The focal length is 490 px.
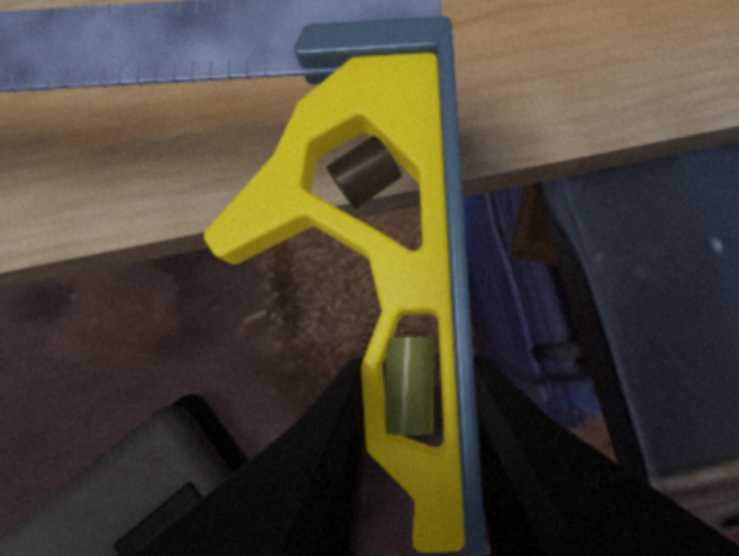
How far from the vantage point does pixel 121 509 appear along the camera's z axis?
0.860m

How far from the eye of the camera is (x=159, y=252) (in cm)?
24.3

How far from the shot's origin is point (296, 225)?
124 millimetres

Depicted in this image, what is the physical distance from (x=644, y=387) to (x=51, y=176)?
0.956ft

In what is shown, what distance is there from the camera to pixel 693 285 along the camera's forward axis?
0.229 metres

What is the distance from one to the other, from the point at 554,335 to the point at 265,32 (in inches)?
29.01

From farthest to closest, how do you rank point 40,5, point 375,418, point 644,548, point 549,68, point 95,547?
point 95,547 > point 40,5 > point 549,68 > point 375,418 > point 644,548

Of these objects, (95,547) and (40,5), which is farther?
(95,547)

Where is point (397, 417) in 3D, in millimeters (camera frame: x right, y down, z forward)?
(7, 30, 109)

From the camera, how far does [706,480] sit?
21.6cm

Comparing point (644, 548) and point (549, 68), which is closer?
point (644, 548)

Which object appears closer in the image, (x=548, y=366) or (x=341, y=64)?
(x=341, y=64)

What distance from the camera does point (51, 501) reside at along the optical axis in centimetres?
88.0

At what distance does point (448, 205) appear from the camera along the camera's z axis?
11.3cm

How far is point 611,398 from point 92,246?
26.0 centimetres

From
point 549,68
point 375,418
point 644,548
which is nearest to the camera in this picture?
point 644,548

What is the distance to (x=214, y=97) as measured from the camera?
0.776 ft

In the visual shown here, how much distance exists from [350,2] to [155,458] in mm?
893

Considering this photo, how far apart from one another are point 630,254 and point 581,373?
59.0 centimetres

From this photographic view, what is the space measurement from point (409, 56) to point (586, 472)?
0.339 feet

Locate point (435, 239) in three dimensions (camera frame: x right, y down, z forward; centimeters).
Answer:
(1.6, -0.9, 11.4)

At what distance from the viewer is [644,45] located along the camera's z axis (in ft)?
0.729

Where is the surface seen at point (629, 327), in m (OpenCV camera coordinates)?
(0.126, 0.023, 0.229)
